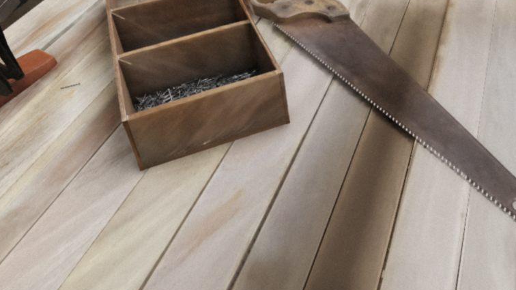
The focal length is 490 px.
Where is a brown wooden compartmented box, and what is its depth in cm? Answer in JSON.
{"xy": [209, 1], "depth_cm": 65.5}
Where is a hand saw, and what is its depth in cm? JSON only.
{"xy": [358, 66], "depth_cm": 59.9}
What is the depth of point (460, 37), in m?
0.626
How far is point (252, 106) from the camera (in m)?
0.516
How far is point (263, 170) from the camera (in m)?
0.505
